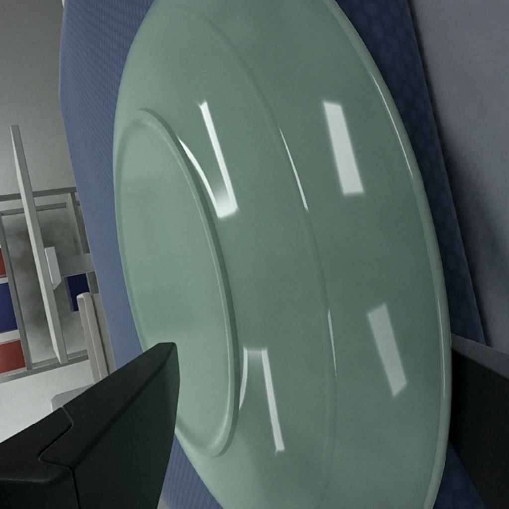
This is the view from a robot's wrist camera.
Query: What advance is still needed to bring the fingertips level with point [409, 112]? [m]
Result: 0.029 meters
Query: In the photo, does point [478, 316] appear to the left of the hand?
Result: no
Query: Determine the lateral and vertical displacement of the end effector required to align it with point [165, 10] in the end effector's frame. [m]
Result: left 0.033 meters; up 0.081 meters
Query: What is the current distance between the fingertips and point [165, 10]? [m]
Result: 0.099 meters
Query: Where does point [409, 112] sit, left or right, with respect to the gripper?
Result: right
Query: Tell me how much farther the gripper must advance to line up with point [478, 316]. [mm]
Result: 19 millimeters
